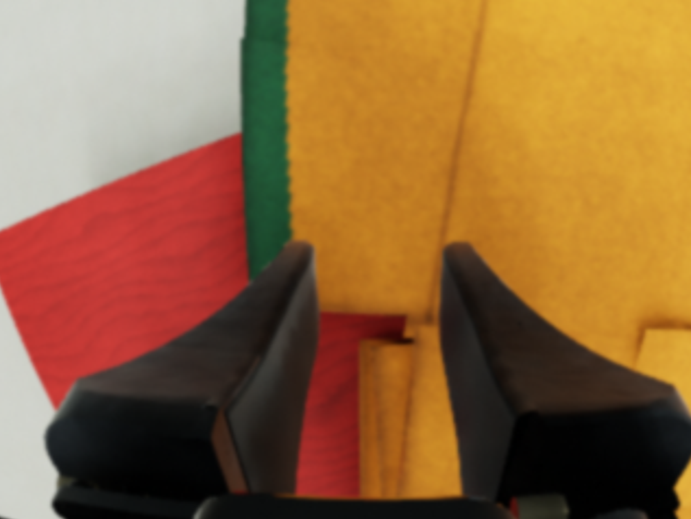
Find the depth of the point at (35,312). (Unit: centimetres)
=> 17.1 cm
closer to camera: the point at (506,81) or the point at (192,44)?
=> The point at (506,81)
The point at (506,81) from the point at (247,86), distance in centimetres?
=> 7.6 cm
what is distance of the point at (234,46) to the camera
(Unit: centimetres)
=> 22.7 cm
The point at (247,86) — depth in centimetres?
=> 15.2 cm
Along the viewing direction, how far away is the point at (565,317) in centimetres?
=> 15.8 cm
